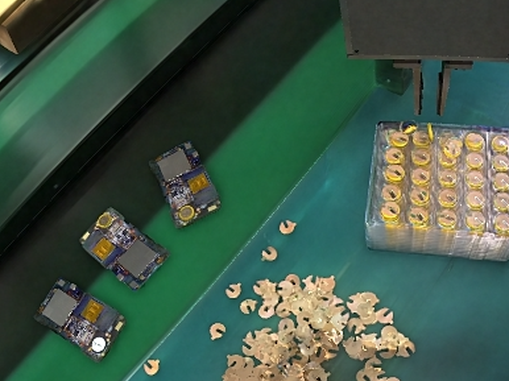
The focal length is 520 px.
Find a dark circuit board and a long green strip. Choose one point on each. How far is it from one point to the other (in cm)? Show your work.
Dark circuit board: at (89, 330), depth: about 63.5 cm
Long green strip: at (282, 94), depth: about 73.7 cm
Difference in the image plane: about 41.6 cm
Depth difference = 73.7 - 63.5 = 10.2 cm
Distance = sqrt(difference in the image plane^2 + depth difference^2) = sqrt(41.6^2 + 10.2^2) = 42.8 cm
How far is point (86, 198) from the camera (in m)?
0.76
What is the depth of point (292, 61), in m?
0.77
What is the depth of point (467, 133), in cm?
53.6
